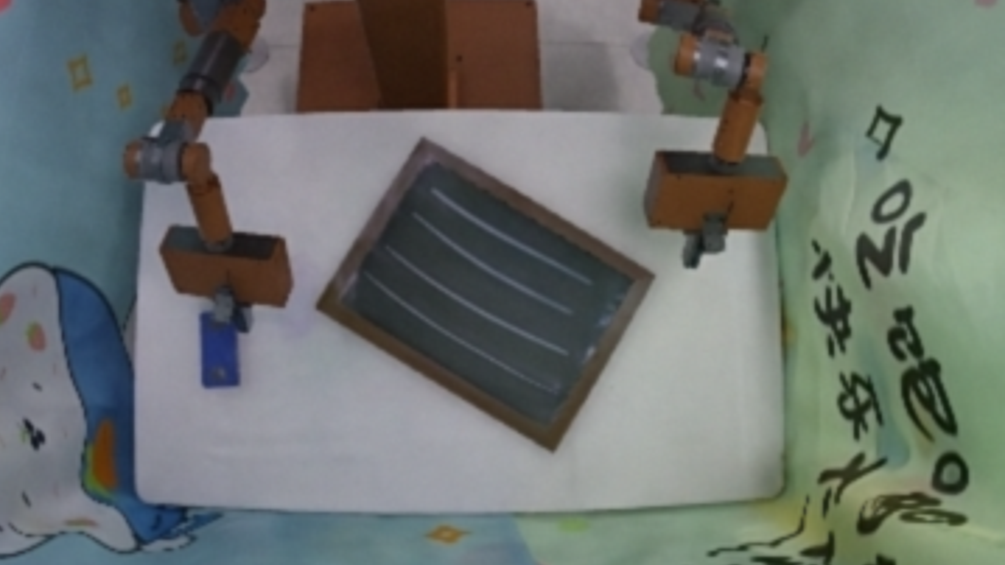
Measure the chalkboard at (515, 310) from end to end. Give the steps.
Physical span ≈ 40.4 cm
Edge pixels: (367, 221), (607, 365)
Span in pixels = √((607 - 367)² + (365 - 221)²) = 280 px
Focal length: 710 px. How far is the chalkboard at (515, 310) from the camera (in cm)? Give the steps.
Depth = focal length × physical span / span in pixels = 710 × 40.4 / 280 = 102.4 cm
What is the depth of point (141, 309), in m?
1.02
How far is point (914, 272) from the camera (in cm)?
58.1
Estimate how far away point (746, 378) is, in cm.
101.8
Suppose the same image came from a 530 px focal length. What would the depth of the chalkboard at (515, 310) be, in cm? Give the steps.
Depth = focal length × physical span / span in pixels = 530 × 40.4 / 280 = 76.5 cm
